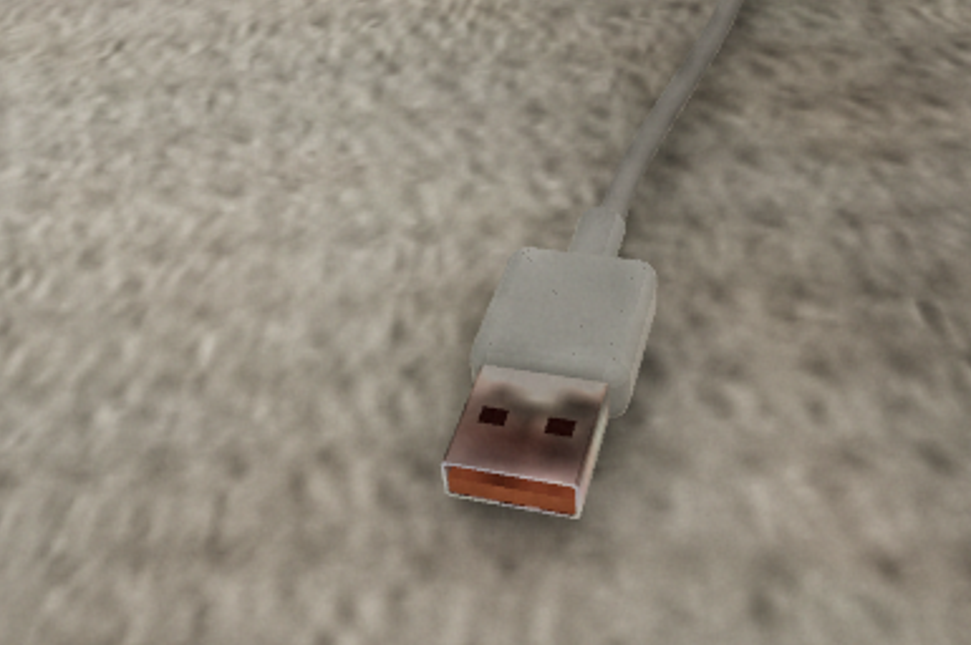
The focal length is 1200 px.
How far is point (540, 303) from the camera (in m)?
0.11
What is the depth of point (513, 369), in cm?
10.9
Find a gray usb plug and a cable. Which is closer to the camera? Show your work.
Gray usb plug: pixel (566, 356), depth ≈ 10.8 cm
Cable: pixel (639, 162), depth ≈ 13.4 cm
Compare the depths: 10.8 < 13.4
Answer: gray usb plug
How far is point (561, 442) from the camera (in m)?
0.10
